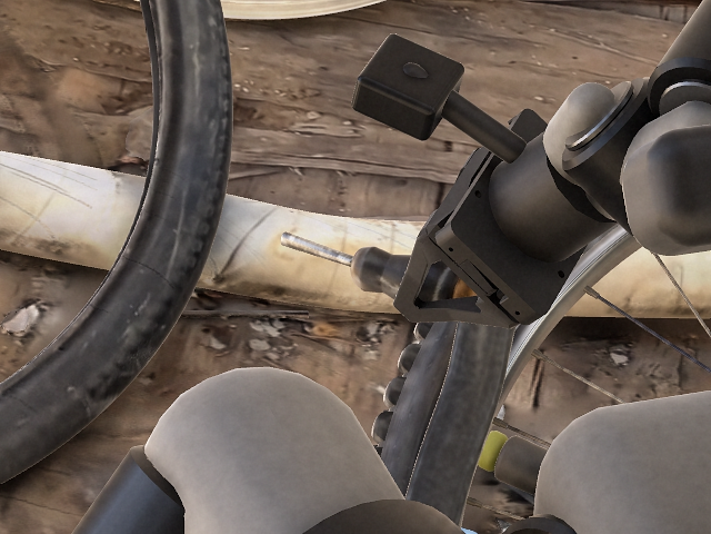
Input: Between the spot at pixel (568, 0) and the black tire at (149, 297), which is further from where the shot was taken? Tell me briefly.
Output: Probably the spot at pixel (568, 0).
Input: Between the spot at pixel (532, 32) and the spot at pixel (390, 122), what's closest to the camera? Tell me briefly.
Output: The spot at pixel (390, 122) is in front.
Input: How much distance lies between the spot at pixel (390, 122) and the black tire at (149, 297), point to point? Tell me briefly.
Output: Around 39 cm, point to point.
